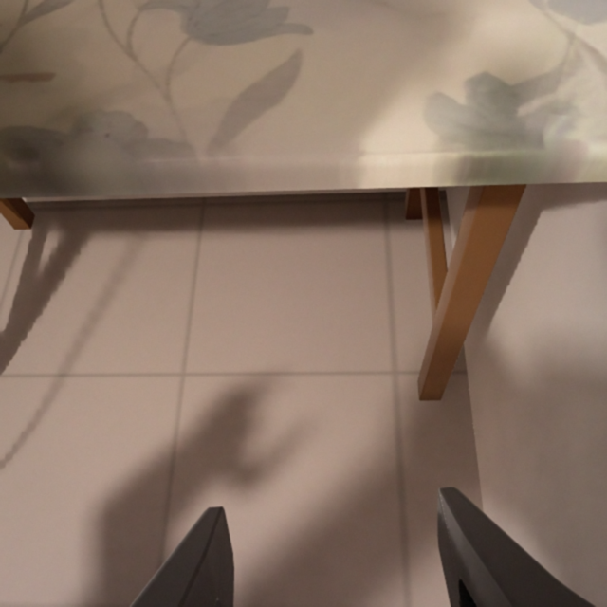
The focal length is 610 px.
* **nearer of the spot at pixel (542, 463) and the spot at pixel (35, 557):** The spot at pixel (542, 463)
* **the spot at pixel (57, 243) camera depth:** 1319 mm
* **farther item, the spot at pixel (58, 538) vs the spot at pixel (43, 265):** The spot at pixel (43, 265)
